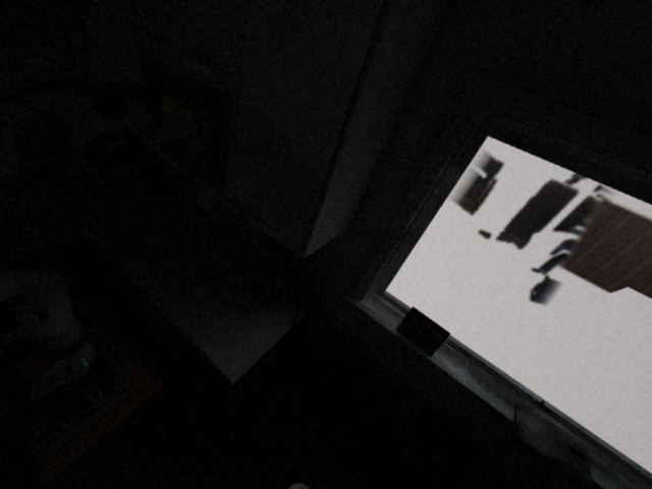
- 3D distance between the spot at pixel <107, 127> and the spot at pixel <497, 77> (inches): 43.6
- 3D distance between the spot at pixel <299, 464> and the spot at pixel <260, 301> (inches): 33.7
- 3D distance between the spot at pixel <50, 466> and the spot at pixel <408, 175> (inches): 59.7
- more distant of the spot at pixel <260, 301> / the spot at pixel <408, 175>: spot at pixel <260, 301>
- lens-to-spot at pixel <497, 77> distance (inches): 29.9
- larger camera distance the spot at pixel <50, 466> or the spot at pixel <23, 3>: spot at pixel <23, 3>
